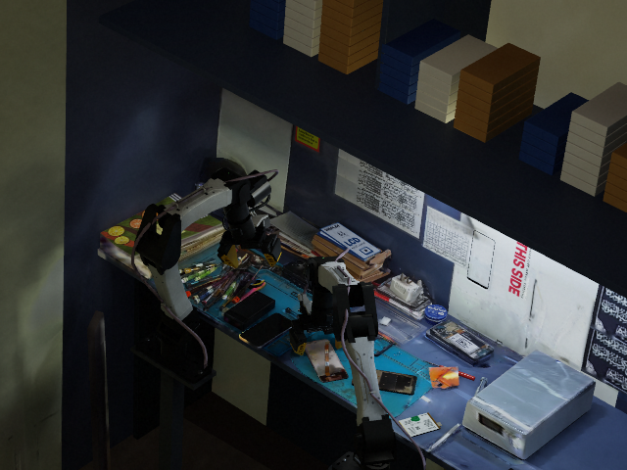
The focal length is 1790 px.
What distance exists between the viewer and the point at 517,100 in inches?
156.81

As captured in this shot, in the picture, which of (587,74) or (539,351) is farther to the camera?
(539,351)

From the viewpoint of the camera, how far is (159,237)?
13.385ft

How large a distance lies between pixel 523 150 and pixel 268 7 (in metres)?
0.751

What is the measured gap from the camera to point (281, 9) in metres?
4.225

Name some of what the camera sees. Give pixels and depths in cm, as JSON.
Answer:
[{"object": "teal silicone mat", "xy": [422, 388], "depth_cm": 433.7}, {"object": "blue silicone mat", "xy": [281, 294], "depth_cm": 460.5}, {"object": "white box-shaped machine", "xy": [508, 423], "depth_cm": 412.4}, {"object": "clear plastic tray", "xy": [400, 319], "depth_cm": 455.2}]

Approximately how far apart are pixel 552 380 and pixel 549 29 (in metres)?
0.847

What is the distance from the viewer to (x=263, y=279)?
15.167 feet

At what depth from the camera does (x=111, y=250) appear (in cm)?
468.4

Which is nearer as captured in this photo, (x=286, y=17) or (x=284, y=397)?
(x=286, y=17)

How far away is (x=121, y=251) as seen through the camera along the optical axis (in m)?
4.654

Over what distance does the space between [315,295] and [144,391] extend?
1.008 meters

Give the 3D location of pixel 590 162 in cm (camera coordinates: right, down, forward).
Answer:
(58.4, -15.4, 377.3)

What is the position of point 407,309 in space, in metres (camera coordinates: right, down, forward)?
(0.239, 0.191, 4.567)

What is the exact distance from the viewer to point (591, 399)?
428.4 centimetres

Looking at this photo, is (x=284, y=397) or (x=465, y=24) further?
(x=284, y=397)

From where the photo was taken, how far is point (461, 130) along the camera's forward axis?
156.78 inches

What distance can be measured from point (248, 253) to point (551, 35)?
1.129 meters
